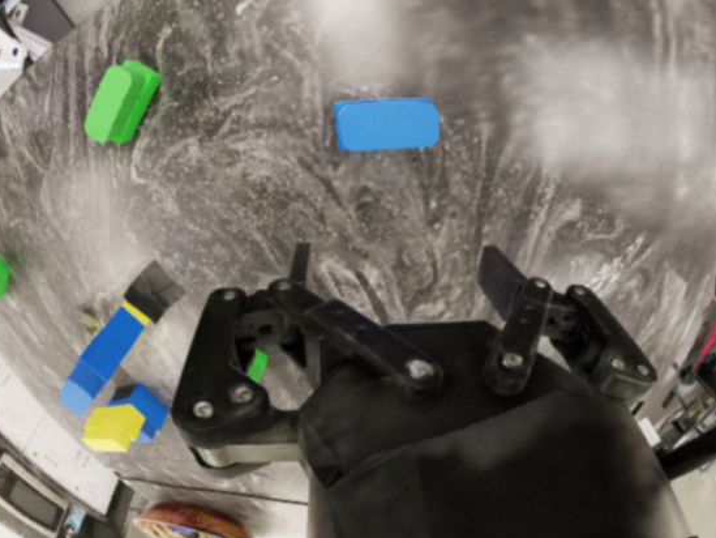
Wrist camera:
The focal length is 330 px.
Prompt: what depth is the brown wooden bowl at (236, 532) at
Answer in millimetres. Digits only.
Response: 553

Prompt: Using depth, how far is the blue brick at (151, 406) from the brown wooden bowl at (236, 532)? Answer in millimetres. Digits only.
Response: 470

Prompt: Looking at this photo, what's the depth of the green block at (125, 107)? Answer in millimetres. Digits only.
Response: 178

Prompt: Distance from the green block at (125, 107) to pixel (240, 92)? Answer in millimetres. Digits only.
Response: 90

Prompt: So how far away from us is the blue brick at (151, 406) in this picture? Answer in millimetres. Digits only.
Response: 358

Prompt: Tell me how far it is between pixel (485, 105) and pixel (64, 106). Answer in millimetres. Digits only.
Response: 374

